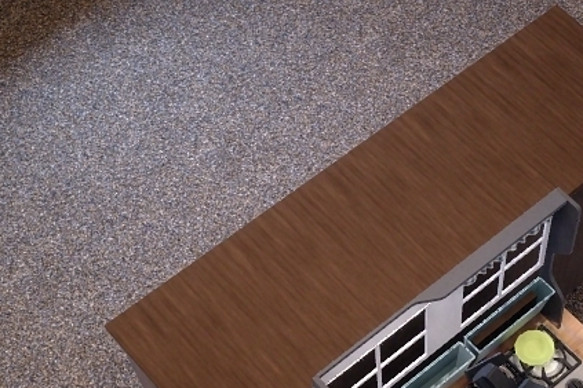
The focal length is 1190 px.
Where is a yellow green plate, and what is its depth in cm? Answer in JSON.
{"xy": [529, 344], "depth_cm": 288.9}
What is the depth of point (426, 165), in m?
2.99
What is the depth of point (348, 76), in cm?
397.8
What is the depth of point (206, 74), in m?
3.98
